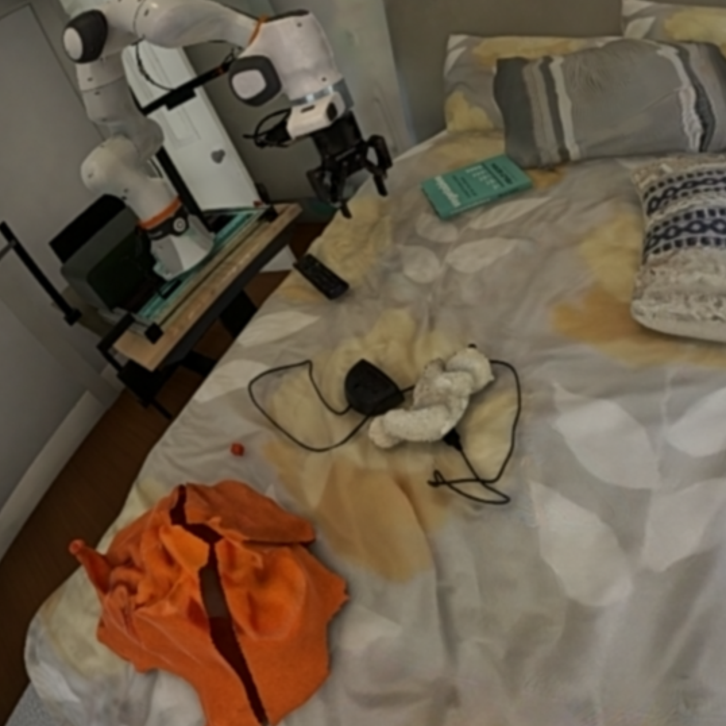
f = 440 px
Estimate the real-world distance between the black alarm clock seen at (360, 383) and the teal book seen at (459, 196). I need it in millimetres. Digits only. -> 549
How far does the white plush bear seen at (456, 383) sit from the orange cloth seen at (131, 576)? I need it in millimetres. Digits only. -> 492
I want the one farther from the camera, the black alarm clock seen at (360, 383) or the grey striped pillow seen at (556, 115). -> grey striped pillow
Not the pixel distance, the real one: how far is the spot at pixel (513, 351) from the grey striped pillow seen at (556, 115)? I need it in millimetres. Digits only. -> 654
